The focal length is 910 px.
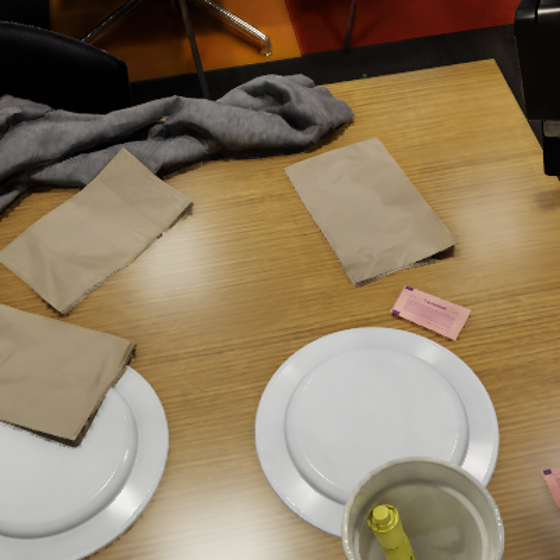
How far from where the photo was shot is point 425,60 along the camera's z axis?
2.199 m

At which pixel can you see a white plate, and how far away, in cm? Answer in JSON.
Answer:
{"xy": [70, 513], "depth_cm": 66.9}

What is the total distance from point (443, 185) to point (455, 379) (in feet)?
0.723

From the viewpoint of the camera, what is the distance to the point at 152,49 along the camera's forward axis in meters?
2.273

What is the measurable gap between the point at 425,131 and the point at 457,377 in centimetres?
29.4

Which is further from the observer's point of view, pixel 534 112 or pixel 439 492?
pixel 439 492

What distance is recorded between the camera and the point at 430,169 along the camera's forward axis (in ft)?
2.899

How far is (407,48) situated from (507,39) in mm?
251

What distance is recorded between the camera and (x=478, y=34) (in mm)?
2253

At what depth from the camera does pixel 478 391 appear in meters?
0.724

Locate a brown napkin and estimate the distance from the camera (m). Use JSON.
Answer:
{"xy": [367, 197], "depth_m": 0.862}

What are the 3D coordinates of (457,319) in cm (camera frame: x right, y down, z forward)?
(15.0, 3.3, 76.8)

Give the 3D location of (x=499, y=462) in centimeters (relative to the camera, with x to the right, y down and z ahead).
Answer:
(16.5, 13.8, 68.8)

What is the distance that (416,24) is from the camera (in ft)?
7.499

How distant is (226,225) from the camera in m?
0.852

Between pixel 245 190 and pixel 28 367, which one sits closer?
pixel 28 367

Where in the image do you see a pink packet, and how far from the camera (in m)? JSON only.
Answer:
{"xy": [426, 314], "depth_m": 0.772}

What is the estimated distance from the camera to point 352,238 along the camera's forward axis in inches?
32.73

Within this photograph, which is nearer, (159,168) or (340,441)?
(340,441)

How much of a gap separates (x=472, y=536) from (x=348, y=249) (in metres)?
0.341
